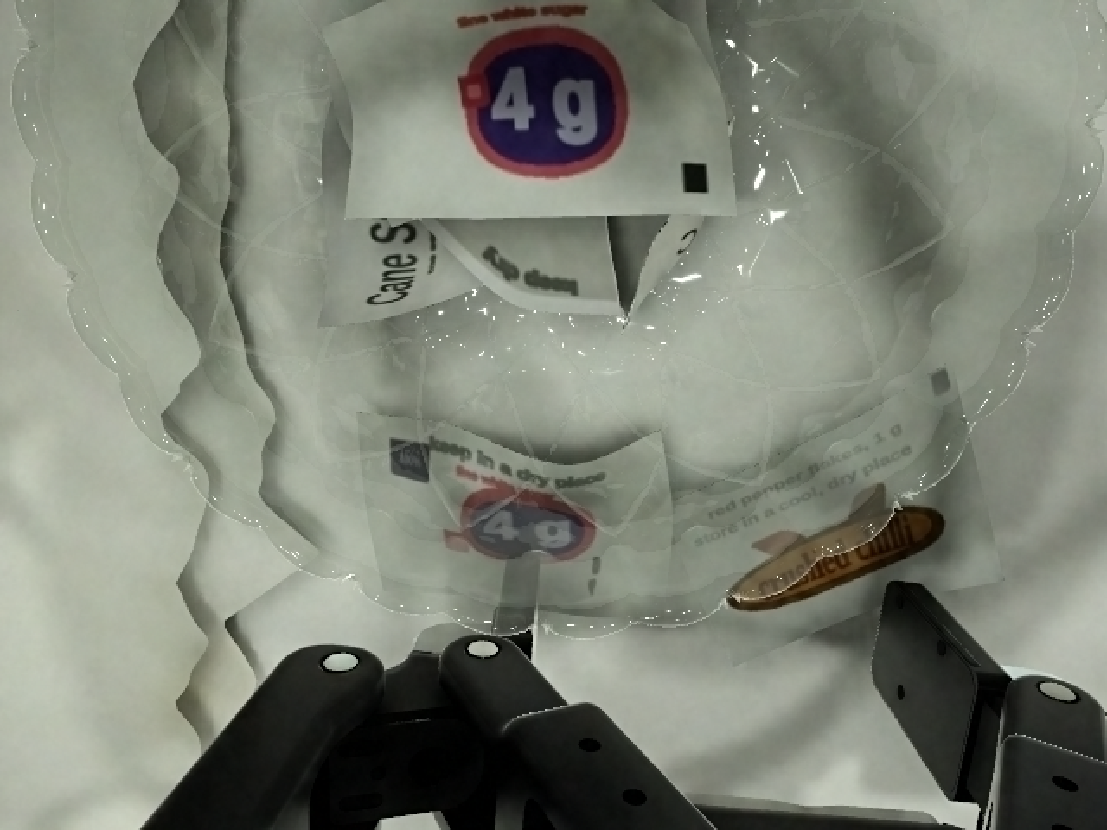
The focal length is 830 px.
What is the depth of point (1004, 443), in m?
0.164
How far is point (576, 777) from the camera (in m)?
0.085
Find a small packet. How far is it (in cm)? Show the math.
Location: (545, 111)
Endpoints: (351, 109), (726, 109)
Apparent span = 726 − 351 = 375 px
Physical span ≈ 5.6 cm
Depth = focal length × physical span ÷ apparent span = 830 × 5.6 ÷ 375 = 12.4 cm
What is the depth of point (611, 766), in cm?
8.7
